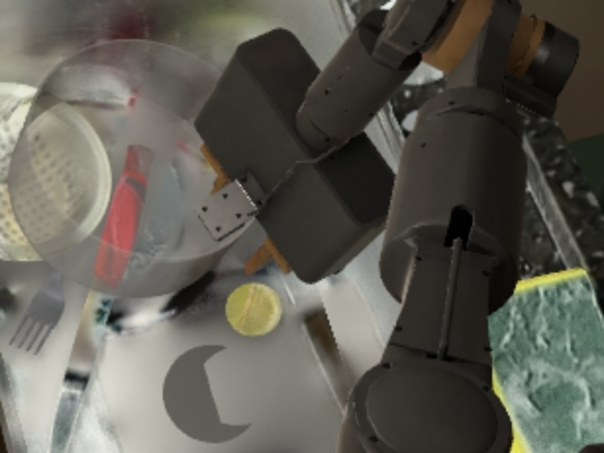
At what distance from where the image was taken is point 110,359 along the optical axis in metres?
1.118

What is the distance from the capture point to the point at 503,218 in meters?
0.679

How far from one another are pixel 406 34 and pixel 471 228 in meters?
0.176

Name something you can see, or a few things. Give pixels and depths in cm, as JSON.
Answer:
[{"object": "fork", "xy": [46, 301], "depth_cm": 112.5}]

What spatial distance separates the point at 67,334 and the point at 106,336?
3.0 centimetres

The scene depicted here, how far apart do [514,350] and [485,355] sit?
0.968ft

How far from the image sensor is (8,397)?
1088 millimetres

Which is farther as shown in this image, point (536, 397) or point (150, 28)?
point (150, 28)

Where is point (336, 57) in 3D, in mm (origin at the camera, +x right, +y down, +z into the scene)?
(20, -98, 874)

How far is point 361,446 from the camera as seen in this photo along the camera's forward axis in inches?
22.74

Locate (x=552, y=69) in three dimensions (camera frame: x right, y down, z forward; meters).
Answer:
(0.134, -0.084, 0.817)

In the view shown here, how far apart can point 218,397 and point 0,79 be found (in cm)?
30.3

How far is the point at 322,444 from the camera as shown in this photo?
109.3 cm

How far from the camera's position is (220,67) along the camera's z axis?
1.219 metres

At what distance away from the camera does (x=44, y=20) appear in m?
1.121

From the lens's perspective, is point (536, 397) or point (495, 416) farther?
point (536, 397)

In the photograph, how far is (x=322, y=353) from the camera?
1126mm
